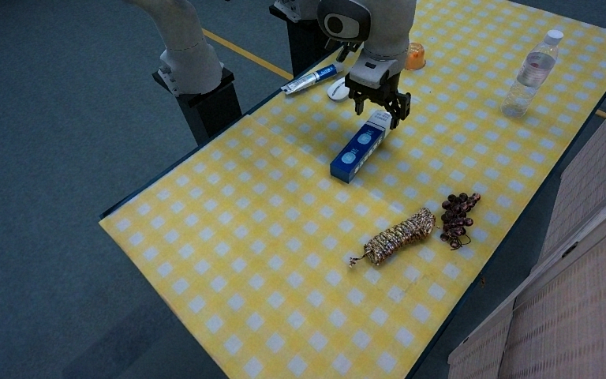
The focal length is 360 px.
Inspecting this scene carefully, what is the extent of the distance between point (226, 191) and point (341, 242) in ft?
1.008

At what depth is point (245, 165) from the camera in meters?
0.922

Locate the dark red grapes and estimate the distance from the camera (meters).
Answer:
(459, 206), 0.761 meters

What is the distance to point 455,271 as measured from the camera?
0.717 m

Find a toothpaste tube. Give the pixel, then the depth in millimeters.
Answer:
[319, 74], 1062 millimeters

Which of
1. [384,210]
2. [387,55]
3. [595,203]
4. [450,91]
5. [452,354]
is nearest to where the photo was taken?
[387,55]

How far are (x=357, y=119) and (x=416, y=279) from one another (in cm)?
46.3

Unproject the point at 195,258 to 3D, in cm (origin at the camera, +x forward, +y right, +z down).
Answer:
(78.0, -23.1, 14.8)

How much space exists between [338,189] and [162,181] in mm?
441

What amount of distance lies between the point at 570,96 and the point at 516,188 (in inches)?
14.59

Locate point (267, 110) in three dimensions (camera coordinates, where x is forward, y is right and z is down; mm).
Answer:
(1033, -100, -223)

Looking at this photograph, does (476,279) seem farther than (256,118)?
No

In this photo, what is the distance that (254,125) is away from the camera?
100.3 centimetres

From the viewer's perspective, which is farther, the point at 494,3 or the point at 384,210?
the point at 494,3

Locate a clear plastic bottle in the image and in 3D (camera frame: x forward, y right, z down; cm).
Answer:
(528,73), at (83.6, 51.8, -26.8)

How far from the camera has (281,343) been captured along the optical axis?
26.17 inches

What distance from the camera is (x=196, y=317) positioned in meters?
0.706

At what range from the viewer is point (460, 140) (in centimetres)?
91.3

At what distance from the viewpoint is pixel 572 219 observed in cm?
123.3

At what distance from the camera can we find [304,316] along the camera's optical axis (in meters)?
0.690
